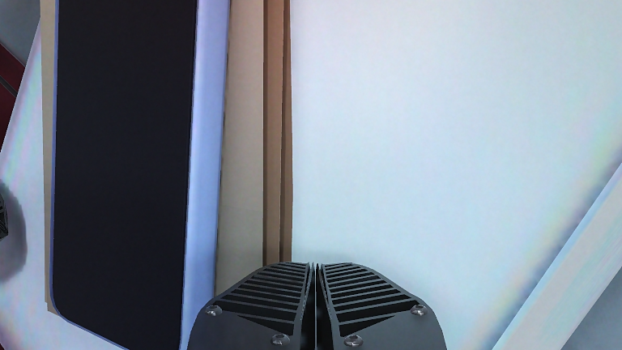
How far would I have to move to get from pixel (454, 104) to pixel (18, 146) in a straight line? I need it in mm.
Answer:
The direct distance between pixel (454, 104) and pixel (18, 146) works out to 211 millimeters.
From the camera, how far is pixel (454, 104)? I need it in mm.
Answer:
The depth of pixel (454, 104) is 177 millimeters.
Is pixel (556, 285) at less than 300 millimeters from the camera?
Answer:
Yes.
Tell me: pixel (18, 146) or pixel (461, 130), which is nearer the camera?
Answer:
Of pixel (461, 130) and pixel (18, 146), the one nearer the lens is pixel (461, 130).
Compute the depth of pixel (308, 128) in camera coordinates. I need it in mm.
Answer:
Seen from the camera, pixel (308, 128) lies at a depth of 206 millimeters.
